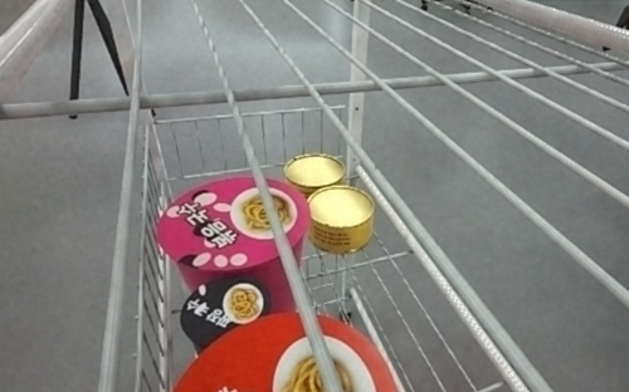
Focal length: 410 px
**Question:** Estimate the distance that separates point [258, 269] and the yellow tin located at [339, 211].
**Answer:** roughly 17.5 centimeters

**Question:** Straight-line distance, point [94, 181] to point [327, 57]?
**Answer:** roughly 134.8 centimeters

**Question:** For my depth test, please say which of point [151, 342] and the yellow tin located at [339, 211] is the farther object.
**Answer:** point [151, 342]

**Question:** Depth to point [258, 269], please.
**Answer:** roughly 28.5 centimeters

**Question:** What's the distance from my viewpoint to point [567, 371]?
**Answer:** roughly 65.9 centimeters

**Question:** Estimate the distance that separates point [567, 371] and point [435, 175].
**Answer:** roughly 64.1 centimeters

**Question:** Give me the depth of point [435, 175].
**Answer:** roughly 117.9 centimeters

